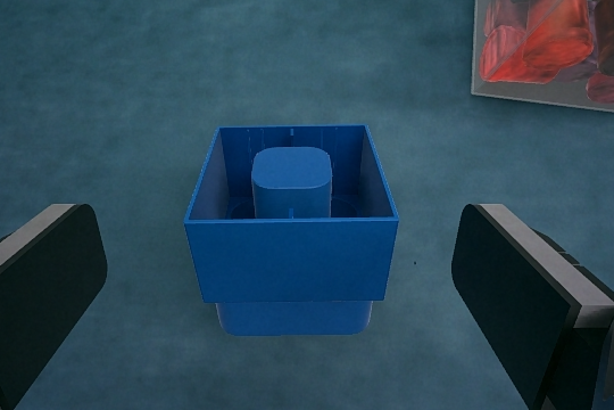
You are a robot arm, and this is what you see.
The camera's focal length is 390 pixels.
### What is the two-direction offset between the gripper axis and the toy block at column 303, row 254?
1 centimetre right and 2 centimetres down

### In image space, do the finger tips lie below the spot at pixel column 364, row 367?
no

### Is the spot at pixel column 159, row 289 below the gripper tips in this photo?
yes

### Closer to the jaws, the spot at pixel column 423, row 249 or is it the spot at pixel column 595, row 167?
the spot at pixel column 423, row 249

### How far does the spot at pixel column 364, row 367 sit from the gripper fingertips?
12 centimetres

